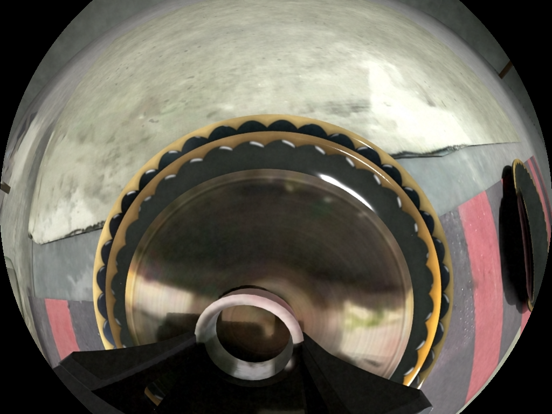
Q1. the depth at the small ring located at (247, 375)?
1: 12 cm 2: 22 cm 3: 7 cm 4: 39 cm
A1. 3

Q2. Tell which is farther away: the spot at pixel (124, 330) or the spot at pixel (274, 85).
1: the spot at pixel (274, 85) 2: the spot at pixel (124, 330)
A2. 1

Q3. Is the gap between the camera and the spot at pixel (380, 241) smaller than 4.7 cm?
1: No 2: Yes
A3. 1

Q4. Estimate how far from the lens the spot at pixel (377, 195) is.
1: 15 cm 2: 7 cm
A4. 1

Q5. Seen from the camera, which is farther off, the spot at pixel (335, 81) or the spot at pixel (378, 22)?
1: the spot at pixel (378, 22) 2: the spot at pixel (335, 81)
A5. 1

